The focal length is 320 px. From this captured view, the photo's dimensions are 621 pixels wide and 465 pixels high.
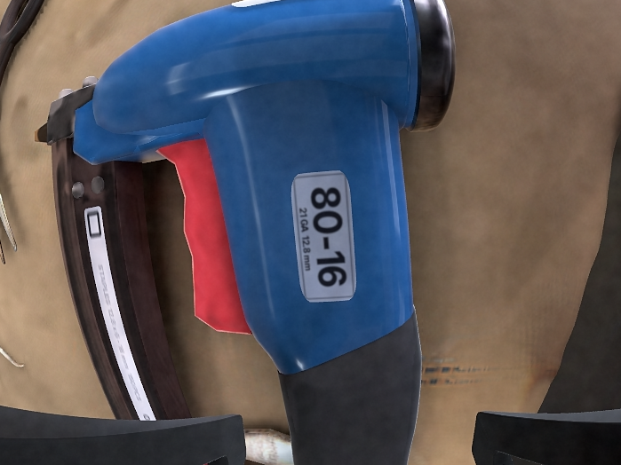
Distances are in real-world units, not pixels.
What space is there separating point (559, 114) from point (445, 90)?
0.071 m

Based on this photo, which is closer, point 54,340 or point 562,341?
point 562,341

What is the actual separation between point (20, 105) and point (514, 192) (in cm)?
23.7

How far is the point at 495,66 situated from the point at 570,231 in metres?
0.068

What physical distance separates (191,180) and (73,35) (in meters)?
0.127

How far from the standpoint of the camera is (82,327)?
9.1 centimetres

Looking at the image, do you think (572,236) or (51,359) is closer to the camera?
(572,236)

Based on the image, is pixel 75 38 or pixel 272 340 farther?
pixel 75 38

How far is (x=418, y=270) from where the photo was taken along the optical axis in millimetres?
101

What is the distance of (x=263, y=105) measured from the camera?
6.6 cm

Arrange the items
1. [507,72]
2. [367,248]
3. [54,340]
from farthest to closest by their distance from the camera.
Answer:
[54,340]
[507,72]
[367,248]

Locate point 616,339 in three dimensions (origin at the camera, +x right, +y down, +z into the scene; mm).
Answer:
(136, 47, 92)

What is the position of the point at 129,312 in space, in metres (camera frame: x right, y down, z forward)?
(-0.057, 0.024, 0.088)

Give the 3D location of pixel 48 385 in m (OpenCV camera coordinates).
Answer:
(-0.155, 0.083, 0.129)

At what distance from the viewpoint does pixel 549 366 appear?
0.098 metres

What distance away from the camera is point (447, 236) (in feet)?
0.326

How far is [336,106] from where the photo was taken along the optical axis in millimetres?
65

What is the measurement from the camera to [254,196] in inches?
2.81

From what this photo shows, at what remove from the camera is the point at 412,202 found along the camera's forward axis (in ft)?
0.328

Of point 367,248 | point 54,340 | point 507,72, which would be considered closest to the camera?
point 367,248

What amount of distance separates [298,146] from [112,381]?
0.334ft

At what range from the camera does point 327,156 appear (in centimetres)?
6.7

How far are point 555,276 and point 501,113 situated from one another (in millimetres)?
64
